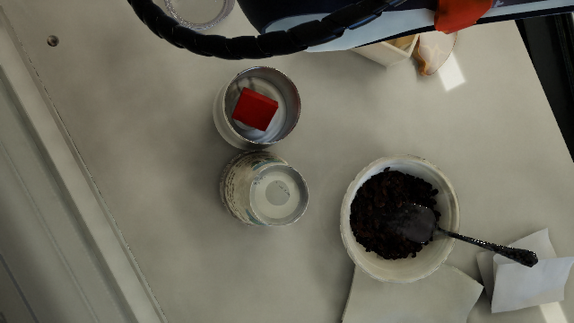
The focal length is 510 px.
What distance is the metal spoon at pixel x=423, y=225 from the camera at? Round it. About 0.64 m from the camera.
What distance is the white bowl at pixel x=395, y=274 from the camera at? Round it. About 0.61 m from the camera.
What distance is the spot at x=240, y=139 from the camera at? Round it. About 0.52 m from the camera.
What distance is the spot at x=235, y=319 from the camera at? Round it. About 0.62 m from the camera.
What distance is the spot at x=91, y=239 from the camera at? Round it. About 0.49 m from the camera.
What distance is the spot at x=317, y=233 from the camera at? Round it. About 0.65 m from the camera.
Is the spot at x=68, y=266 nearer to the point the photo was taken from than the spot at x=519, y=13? no
